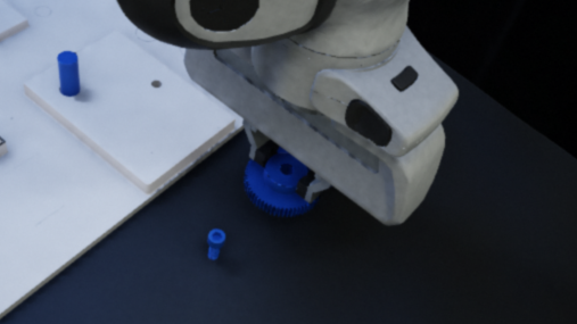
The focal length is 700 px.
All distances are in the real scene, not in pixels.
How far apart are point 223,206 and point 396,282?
0.501 feet

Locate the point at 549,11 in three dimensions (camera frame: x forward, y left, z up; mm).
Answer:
(1146, -426, 245)

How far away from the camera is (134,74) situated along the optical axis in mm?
622

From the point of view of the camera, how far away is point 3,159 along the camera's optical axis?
55.8 cm

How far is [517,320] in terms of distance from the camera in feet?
1.831

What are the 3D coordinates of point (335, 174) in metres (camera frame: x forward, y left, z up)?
(0.477, -0.032, -0.009)

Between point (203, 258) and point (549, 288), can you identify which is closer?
point (203, 258)

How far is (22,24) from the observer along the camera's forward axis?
2.119ft

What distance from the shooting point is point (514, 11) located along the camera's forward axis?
3.904ft

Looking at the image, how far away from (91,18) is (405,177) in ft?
1.279

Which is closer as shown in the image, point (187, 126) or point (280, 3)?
point (280, 3)

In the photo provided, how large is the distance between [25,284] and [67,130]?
14.5cm

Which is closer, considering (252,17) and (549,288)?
(252,17)

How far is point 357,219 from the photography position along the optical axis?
1.940 feet

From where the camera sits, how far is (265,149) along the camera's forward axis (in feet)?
1.765

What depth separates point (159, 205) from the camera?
1.856 ft

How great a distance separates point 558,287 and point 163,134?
1.158ft
